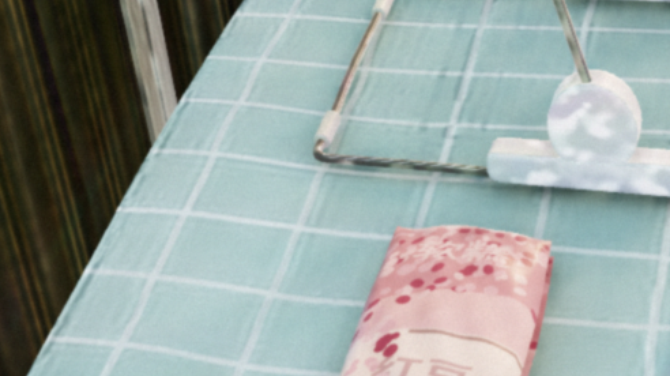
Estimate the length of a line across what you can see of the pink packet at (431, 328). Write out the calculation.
True size ~ 6.2 cm
Opposite edges: (362, 312), (535, 353)
Size in the image = sqrt((535 - 362)**2 + (353 - 312)**2) = 178 px
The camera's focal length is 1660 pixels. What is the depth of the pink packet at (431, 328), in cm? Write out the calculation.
Distance = focal length * true size / size in the image = 1660 * 6.2 / 178 = 57.8 cm
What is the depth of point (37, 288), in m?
1.159
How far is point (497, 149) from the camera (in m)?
0.661
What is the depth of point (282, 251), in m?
0.657
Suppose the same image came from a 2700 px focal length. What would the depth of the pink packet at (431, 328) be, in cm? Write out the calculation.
Distance = focal length * true size / size in the image = 2700 * 6.2 / 178 = 94.0 cm
